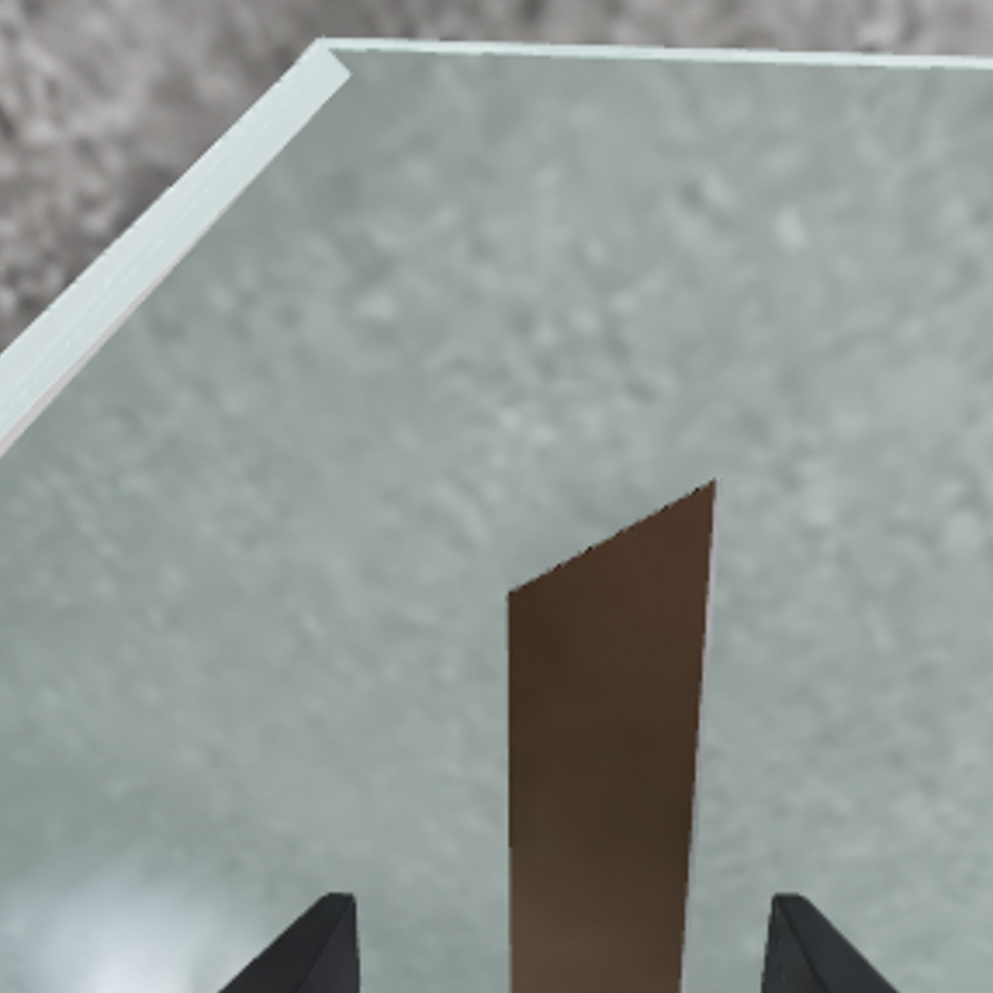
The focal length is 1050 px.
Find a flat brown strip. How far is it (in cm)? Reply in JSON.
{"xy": [621, 783], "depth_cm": 9.8}
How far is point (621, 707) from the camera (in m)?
0.10
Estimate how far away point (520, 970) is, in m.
0.11
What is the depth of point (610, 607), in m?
0.09
